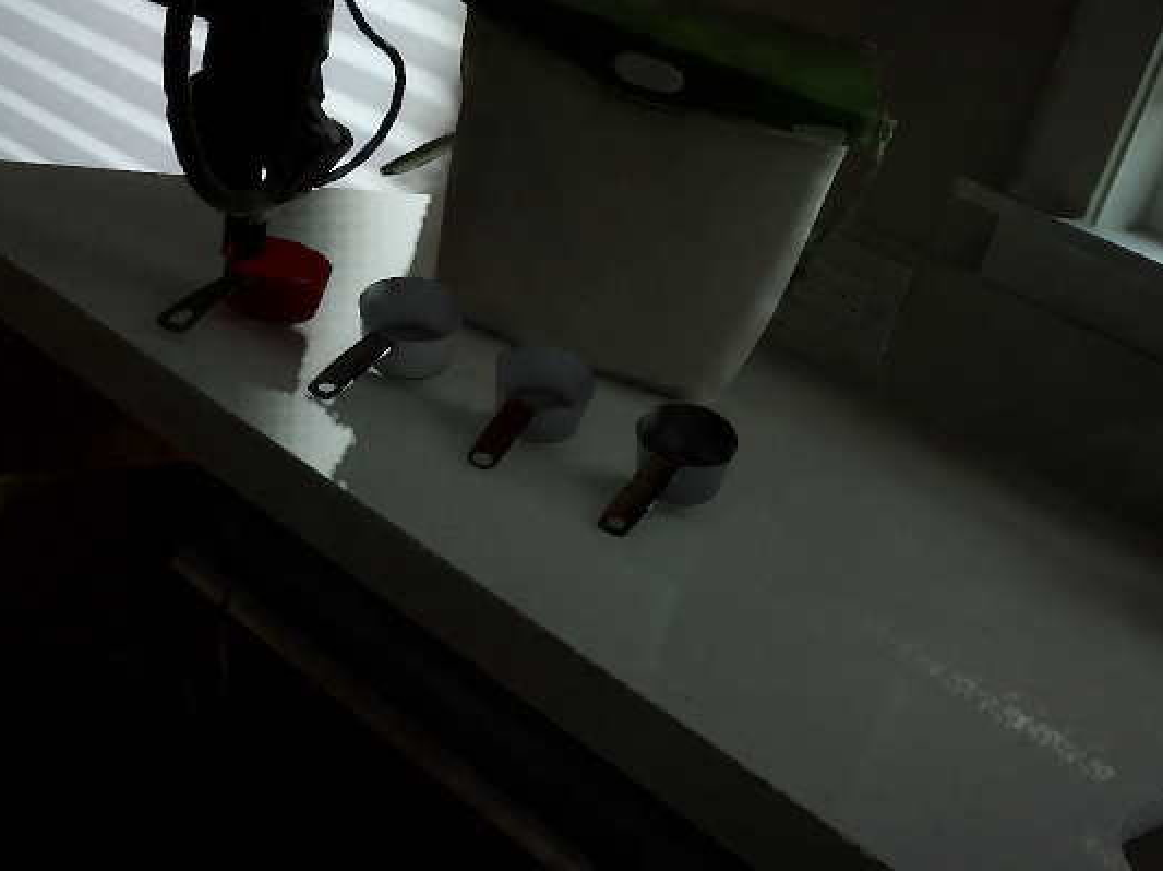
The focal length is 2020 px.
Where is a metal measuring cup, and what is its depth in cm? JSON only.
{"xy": [404, 337], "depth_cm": 118.8}
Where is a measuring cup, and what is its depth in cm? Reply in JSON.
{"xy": [273, 300], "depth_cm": 116.7}
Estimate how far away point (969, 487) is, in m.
1.321
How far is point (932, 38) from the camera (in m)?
1.470
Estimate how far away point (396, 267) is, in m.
1.400
